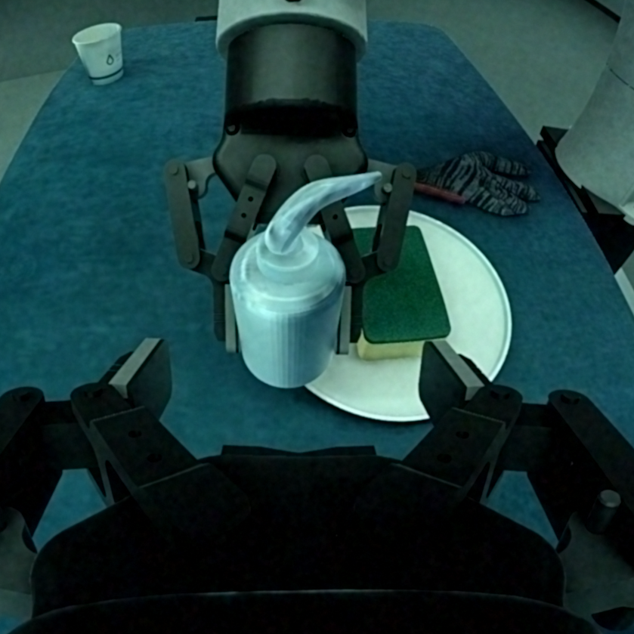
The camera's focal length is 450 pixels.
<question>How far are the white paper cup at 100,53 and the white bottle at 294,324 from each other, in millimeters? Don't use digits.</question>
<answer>five hundred fifty-one millimetres</answer>
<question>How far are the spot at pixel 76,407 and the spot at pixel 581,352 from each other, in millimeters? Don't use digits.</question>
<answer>three hundred eighty-four millimetres</answer>
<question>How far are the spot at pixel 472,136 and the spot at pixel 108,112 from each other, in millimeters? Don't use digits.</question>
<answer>four hundred seventy-four millimetres</answer>
